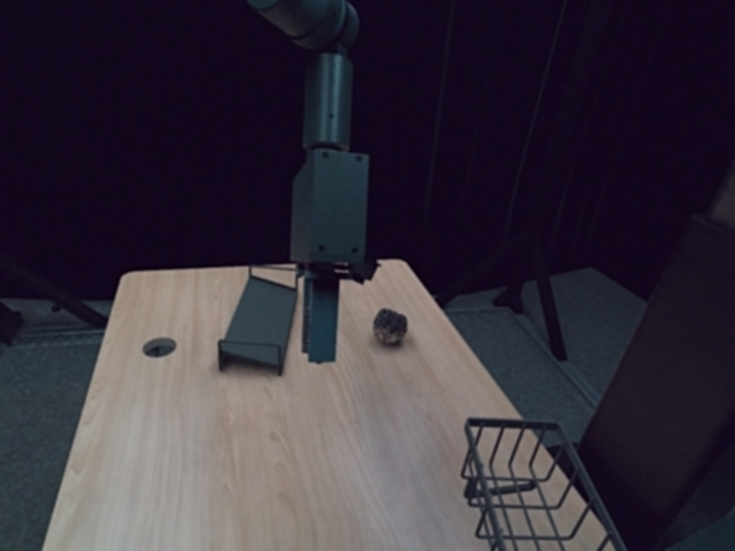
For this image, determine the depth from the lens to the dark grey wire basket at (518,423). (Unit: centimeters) 41.2 cm
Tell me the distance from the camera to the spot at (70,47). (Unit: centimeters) 149.1 cm
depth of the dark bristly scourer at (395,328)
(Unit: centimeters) 77.6 cm
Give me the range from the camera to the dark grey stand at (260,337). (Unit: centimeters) 74.2 cm
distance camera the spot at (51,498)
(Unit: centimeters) 115.3 cm
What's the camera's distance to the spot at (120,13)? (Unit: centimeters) 145.5 cm
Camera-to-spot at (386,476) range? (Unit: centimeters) 57.1 cm
